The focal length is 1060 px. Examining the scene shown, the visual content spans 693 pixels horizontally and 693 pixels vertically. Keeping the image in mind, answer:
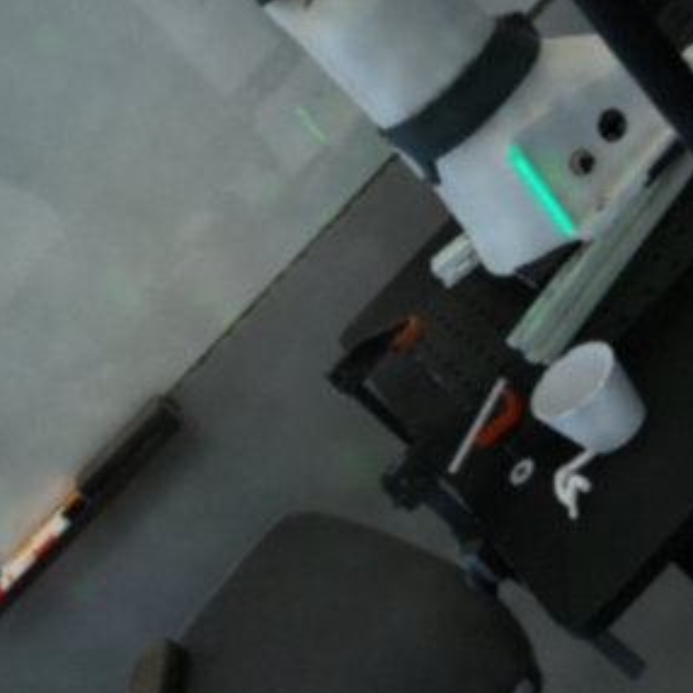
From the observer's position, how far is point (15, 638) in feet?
3.975

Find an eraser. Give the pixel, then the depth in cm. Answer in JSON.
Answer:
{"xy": [151, 677], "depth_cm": 102.5}

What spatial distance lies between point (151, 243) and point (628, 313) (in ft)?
2.001

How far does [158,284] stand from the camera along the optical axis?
1.156m

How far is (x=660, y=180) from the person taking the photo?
29.07 inches

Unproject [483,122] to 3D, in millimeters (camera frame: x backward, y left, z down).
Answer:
(-726, -94, -154)

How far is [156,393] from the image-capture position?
1.157 metres

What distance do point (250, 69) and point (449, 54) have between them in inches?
17.84

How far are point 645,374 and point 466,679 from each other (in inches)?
10.19

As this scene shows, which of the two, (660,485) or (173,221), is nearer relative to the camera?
(660,485)

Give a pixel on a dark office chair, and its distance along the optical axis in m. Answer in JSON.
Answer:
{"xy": [379, 672], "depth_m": 0.824}

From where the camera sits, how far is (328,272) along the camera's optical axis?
3.933ft

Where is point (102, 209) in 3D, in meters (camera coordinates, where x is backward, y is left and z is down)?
(-1.124, 0.248, -0.140)

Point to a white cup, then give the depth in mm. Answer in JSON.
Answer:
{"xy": [563, 403], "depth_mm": 644}

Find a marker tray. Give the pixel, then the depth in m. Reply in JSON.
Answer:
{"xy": [81, 517], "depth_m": 1.116}

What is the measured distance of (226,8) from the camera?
43.50 inches

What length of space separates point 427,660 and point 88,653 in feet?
1.916

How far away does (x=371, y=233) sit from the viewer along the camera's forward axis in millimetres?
1200

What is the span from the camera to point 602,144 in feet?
2.445

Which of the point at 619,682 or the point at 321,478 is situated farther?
the point at 619,682
